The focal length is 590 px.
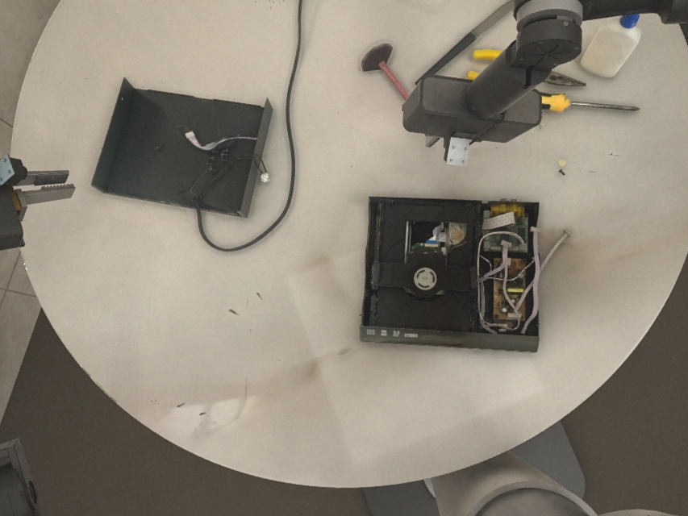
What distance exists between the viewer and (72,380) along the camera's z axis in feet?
5.278

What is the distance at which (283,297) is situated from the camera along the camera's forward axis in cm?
83.1

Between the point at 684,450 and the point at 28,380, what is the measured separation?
1714 millimetres

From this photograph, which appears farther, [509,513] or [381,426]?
[381,426]

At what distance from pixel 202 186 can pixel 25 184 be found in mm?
234

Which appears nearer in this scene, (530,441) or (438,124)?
(438,124)

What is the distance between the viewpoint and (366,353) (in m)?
0.804

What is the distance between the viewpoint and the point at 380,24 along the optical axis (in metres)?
0.903

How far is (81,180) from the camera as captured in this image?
89.9cm

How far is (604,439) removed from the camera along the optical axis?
144.7 centimetres

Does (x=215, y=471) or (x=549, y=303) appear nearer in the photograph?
(x=549, y=303)

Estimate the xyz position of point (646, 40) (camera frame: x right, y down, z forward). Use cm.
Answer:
(44.3, -31.8, 85.6)

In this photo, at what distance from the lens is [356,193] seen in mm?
852

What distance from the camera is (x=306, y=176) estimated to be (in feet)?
2.837

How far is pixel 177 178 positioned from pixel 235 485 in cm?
94.5

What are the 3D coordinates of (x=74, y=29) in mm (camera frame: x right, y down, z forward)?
(-437, -371, 954)

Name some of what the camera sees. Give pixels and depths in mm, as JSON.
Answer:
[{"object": "black handled knife", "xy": [472, 36], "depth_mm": 875}, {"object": "white glue bottle", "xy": [606, 59], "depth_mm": 808}, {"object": "flat cable", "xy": [535, 307], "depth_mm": 764}, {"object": "black power cord", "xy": [203, 236], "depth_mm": 855}]

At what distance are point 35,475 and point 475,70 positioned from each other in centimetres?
150.1
